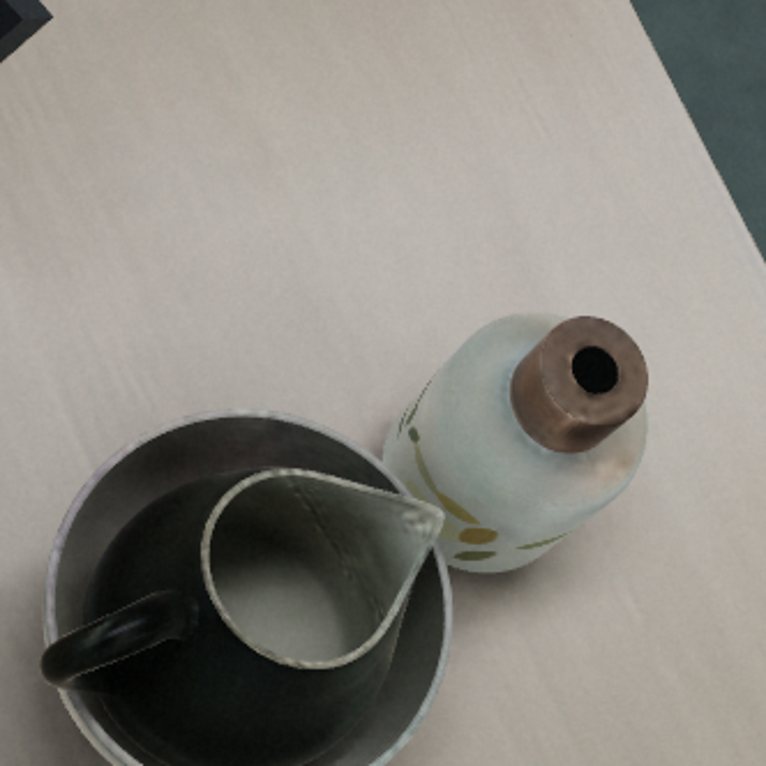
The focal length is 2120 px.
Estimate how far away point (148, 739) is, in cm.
59.0
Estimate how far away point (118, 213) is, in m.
0.694
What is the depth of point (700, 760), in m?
0.710
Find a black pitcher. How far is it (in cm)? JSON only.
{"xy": [289, 644], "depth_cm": 64.3}
